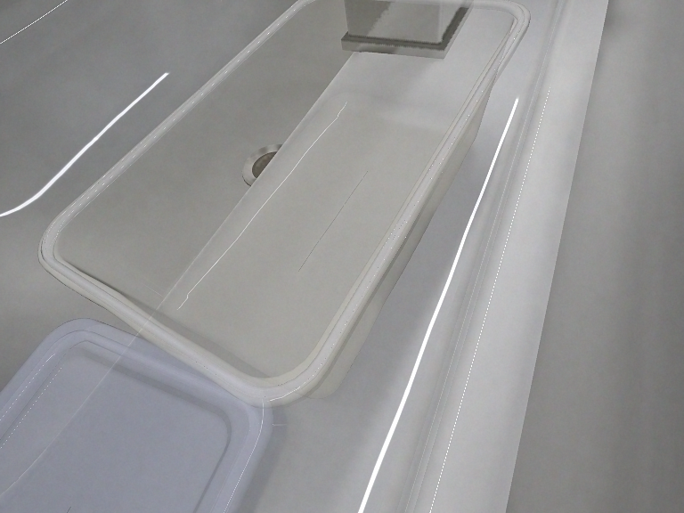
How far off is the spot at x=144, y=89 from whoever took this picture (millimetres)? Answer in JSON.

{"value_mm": 400}

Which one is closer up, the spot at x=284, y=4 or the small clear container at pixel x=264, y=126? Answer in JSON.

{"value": "small clear container at pixel x=264, y=126"}

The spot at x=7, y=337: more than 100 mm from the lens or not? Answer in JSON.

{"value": true}

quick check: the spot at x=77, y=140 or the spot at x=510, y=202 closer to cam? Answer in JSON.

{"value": "spot at x=510, y=202"}

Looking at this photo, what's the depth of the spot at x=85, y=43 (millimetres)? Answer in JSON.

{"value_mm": 362}

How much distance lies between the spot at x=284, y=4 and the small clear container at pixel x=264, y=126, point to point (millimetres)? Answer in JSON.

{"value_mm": 427}

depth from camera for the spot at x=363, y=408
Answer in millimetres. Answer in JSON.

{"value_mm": 99}

